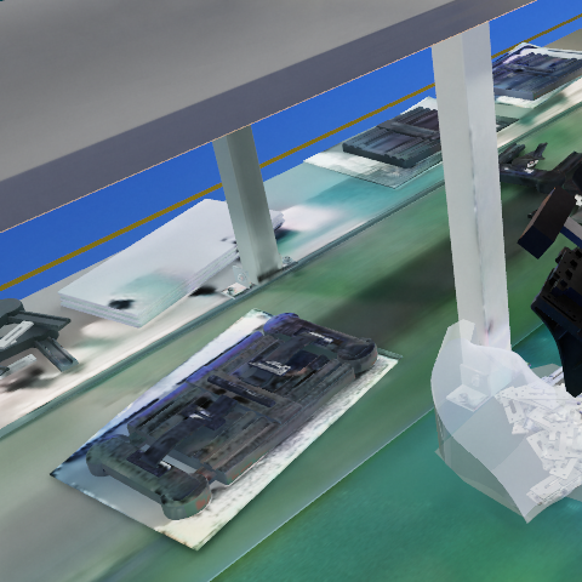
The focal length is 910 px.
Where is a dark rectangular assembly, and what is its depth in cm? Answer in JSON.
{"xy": [274, 375], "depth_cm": 112.7}
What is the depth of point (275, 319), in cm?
123.3
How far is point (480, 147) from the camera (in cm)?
92.1
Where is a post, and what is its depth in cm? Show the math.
Pixel: (481, 302)
Endpoints: (446, 190), (499, 186)
Size in pixels = sqrt((499 - 446)**2 + (190 - 186)**2) = 53 px
Real size ~ 5.6 cm
Distance = focal length * real size / size in pixels = 910 * 5.6 / 53 = 96.2 cm
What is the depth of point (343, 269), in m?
1.378
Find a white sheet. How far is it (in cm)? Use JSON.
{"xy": [228, 501], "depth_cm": 96.6}
